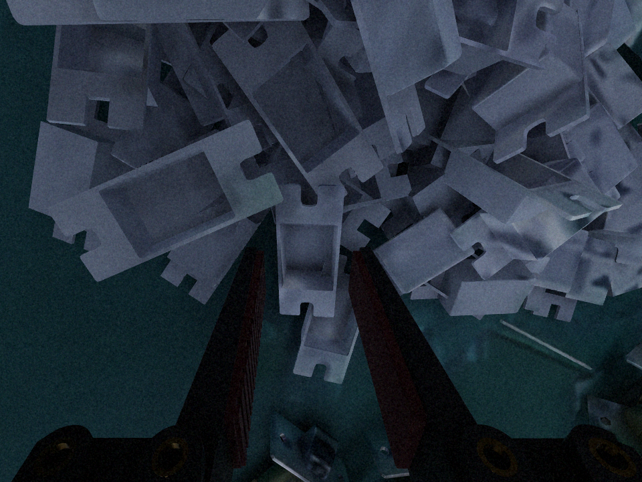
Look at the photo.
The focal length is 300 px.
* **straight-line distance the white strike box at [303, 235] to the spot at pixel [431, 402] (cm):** 8
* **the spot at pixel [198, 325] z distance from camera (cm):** 14
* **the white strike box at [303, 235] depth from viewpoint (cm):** 13
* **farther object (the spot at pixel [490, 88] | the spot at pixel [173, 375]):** spot at pixel [173, 375]
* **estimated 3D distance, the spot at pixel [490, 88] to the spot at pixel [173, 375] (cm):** 18
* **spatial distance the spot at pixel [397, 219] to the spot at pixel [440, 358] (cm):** 9
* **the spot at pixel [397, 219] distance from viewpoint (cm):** 15
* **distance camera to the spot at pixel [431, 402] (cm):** 7
